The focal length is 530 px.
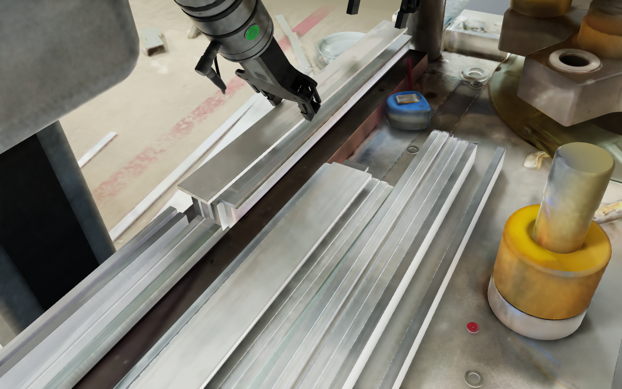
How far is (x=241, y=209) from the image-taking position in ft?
1.847

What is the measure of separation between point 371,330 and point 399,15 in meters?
0.396

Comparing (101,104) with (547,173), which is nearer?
(547,173)

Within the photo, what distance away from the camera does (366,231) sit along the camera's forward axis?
21.06 inches

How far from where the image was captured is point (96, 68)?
1.414 ft

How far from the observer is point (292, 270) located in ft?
1.581

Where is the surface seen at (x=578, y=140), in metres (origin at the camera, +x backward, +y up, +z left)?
(-0.673, 0.069, -0.338)

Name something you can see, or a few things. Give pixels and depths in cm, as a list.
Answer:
- bar (252, 337): 45.0 cm
- yellow cylinder (552, 289): 42.0 cm
- flat metal strip (186, 348): 42.7 cm

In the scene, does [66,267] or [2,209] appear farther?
[66,267]

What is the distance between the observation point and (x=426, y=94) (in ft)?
2.545

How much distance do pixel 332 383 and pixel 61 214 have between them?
0.431 metres

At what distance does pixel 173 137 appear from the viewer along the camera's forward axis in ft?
6.987

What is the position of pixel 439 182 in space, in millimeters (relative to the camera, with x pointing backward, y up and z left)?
(-584, 14, -141)

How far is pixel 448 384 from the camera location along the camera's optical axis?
0.439m

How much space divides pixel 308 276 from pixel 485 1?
0.756 m

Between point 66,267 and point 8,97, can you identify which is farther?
point 66,267

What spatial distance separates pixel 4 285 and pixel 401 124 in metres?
0.530

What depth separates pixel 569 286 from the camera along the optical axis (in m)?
0.415
